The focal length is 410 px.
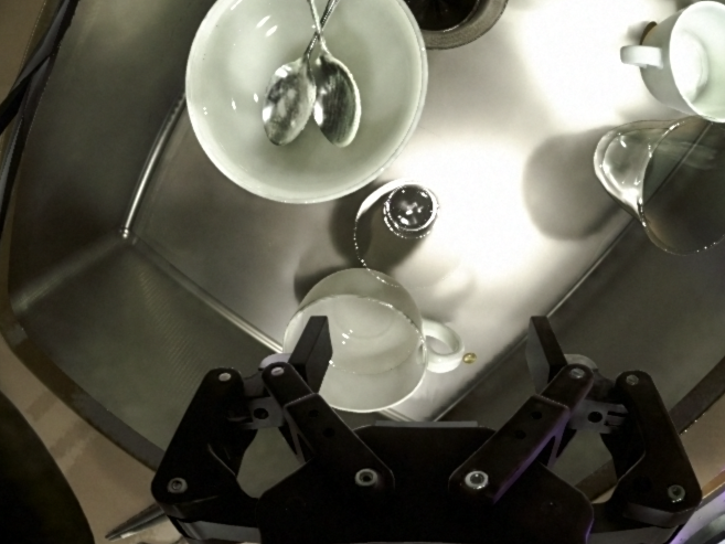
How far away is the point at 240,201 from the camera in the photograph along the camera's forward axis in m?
0.346

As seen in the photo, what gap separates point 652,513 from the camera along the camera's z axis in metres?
0.068

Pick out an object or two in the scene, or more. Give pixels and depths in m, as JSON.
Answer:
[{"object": "white bowl", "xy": [295, 107], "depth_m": 0.257}, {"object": "clear glass", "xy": [684, 176], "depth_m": 0.229}, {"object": "small glass", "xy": [420, 227], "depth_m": 0.320}]

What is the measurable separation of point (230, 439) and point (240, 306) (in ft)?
0.873

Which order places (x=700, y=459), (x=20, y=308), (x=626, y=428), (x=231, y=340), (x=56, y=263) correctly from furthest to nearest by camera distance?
(x=231, y=340)
(x=56, y=263)
(x=20, y=308)
(x=700, y=459)
(x=626, y=428)

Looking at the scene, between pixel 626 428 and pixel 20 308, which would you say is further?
pixel 20 308

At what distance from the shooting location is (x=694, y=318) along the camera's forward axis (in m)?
0.208

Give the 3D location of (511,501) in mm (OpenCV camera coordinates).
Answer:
(33, 56, 83)

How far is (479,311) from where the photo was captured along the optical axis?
1.177ft

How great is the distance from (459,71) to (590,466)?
309 mm

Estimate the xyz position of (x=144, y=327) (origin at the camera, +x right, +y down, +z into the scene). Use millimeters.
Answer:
(-194, 53, 327)

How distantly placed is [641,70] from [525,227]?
0.167m

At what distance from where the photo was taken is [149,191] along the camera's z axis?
0.350 metres

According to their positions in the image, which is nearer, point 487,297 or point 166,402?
point 166,402

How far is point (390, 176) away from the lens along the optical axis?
1.057 feet

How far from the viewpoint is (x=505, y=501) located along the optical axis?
0.274 feet

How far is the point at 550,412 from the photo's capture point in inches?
3.91

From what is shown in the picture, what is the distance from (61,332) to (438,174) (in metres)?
0.336
